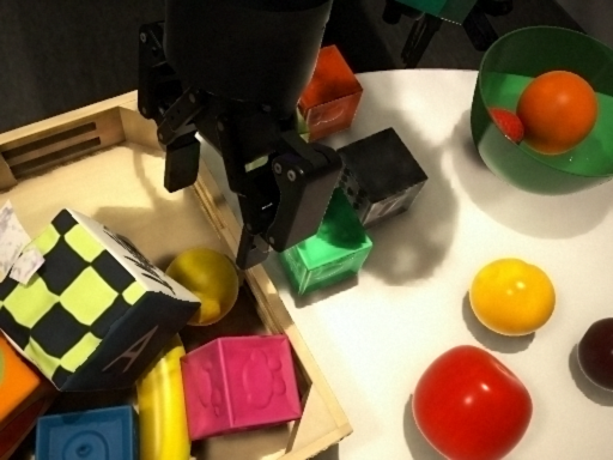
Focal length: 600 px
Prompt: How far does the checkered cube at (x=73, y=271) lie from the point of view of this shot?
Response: 13.2 inches

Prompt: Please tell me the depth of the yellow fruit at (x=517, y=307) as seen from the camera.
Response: 17.1 inches

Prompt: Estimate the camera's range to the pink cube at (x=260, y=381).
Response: 14.7 inches

